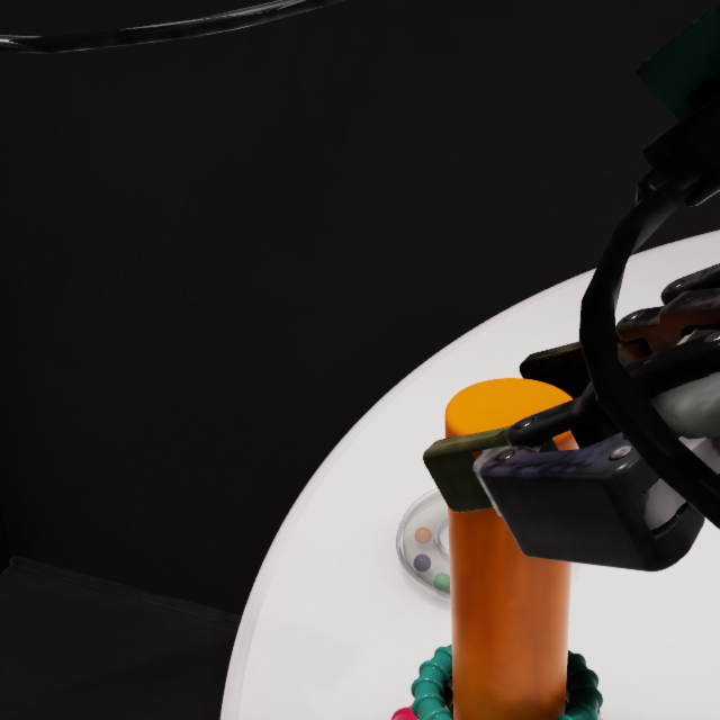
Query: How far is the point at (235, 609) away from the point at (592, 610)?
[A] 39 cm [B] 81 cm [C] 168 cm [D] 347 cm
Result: C
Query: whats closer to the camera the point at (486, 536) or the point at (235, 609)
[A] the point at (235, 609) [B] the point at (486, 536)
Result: B
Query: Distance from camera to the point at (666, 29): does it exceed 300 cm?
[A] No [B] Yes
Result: A
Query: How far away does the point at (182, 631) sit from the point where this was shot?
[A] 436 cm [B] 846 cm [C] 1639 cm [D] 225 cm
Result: D
